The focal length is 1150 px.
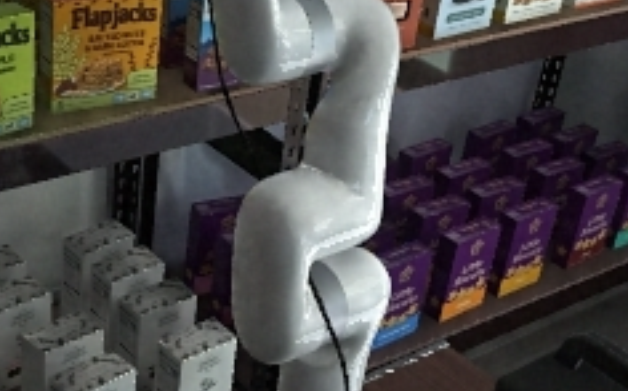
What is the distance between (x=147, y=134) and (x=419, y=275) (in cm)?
81.6

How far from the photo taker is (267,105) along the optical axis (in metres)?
1.678

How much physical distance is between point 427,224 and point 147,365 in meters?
0.661

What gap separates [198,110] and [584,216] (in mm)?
1198

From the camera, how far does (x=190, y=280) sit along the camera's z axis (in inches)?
90.04

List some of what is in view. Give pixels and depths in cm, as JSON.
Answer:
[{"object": "purple box", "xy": [467, 246], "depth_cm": 226.5}]

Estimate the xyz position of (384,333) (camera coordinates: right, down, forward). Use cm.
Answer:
(13.5, 26.6, 221.7)

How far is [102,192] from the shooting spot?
2219 mm

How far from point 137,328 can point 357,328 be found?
2.532 ft

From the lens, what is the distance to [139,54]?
1515 millimetres

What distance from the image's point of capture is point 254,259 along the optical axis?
1163 mm

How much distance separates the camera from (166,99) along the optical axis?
156.6cm

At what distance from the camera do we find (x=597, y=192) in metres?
2.510

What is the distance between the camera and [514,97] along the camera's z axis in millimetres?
2945

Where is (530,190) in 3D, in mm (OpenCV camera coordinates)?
(479, -11, 2588)
